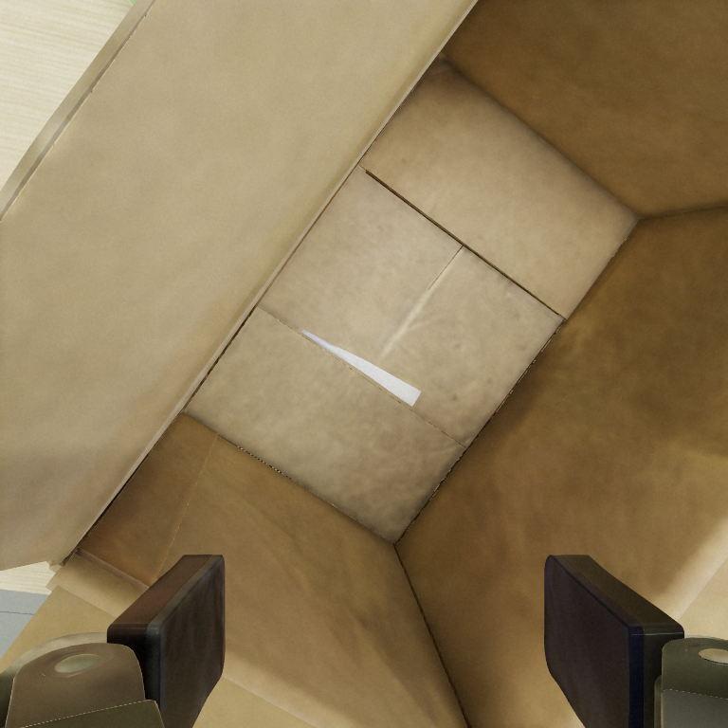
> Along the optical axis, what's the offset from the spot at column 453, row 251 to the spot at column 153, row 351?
-299 millimetres
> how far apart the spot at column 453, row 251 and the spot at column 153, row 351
338 millimetres
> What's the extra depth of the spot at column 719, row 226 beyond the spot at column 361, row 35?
217 millimetres
